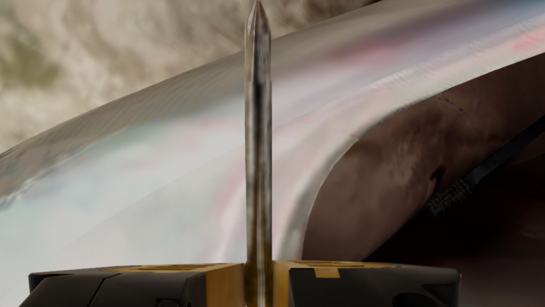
<question>How should I move, left or right, to get my gripper in line with the black wire brush seen at [503, 156]?</question>
<answer>Right</answer>
<question>What's the remaining forward stroke to the black wire brush seen at [503, 156]? (Unit: inches) Round it.</question>
<answer>12 inches</answer>
